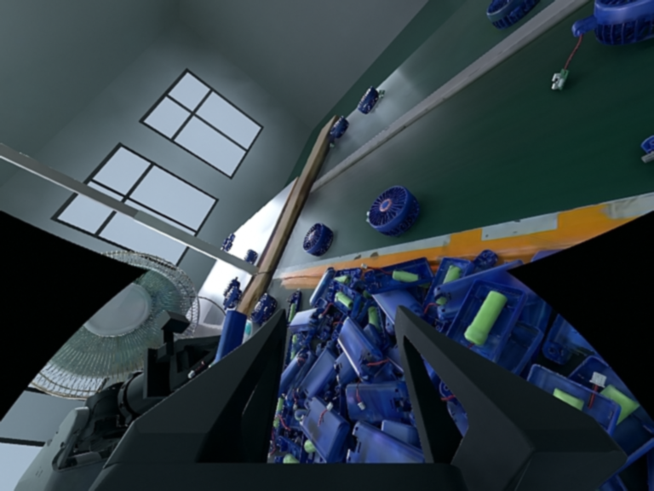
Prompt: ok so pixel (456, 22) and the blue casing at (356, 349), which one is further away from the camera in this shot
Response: Pixel (456, 22).

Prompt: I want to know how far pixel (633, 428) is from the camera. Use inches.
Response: 5.7 in.

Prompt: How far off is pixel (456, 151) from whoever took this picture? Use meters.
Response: 0.420 m.

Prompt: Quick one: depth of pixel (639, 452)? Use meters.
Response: 0.134 m.

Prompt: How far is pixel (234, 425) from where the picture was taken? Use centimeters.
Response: 6.3 cm.

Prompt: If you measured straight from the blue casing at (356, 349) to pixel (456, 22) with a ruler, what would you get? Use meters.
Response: 0.903 m.

